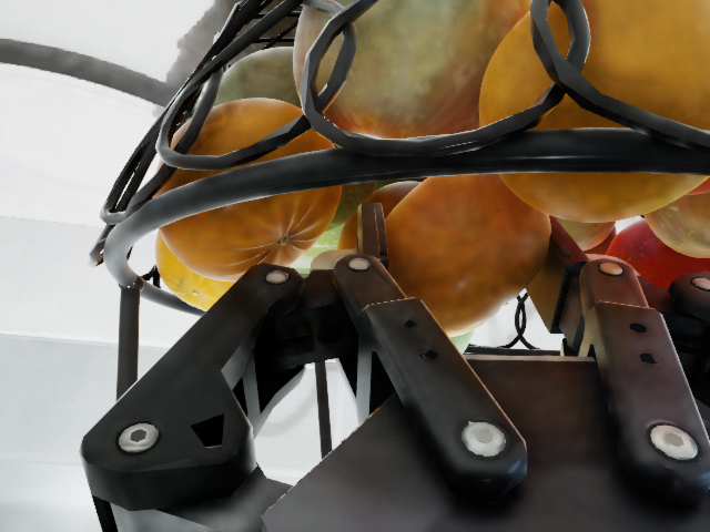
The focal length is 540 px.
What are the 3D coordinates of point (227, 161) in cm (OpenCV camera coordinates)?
(-2.6, -2.1, 11.0)

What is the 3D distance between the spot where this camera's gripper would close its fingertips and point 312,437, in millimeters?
374

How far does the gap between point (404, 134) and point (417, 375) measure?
73 mm

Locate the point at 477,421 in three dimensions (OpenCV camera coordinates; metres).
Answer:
(0.017, 0.022, 0.075)

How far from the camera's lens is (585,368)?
9.8 centimetres

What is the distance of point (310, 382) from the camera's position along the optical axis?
50.9 cm

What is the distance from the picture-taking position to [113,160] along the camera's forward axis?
35.2 centimetres

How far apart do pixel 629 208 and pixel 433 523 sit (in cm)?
7.3

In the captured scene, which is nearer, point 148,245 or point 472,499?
point 472,499

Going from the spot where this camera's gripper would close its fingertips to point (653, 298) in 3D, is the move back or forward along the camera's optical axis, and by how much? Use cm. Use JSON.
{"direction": "back", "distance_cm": 4.7}

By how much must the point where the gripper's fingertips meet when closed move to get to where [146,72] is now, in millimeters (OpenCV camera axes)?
(-128, -81, 87)

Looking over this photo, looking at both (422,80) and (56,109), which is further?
(56,109)

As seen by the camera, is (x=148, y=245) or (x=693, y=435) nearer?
(x=693, y=435)

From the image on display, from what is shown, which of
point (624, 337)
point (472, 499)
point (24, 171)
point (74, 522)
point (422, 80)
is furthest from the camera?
point (74, 522)

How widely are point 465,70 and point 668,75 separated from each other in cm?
4.6

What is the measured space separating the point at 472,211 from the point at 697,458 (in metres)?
0.07

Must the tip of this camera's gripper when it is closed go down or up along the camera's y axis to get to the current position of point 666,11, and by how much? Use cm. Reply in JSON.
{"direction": "up", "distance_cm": 3.3}

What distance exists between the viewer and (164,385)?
8.7cm

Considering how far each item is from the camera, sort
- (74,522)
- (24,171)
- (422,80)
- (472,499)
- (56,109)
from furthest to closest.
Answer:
(74,522)
(24,171)
(56,109)
(422,80)
(472,499)

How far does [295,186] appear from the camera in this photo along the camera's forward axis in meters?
0.10

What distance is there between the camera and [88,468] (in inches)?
2.93

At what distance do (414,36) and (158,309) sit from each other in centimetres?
42.6

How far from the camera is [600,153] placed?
0.278 feet

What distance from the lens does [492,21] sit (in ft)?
0.41

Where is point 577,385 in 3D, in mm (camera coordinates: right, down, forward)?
(38, 21, 94)

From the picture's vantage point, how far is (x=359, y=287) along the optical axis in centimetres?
11.3

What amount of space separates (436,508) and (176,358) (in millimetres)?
49
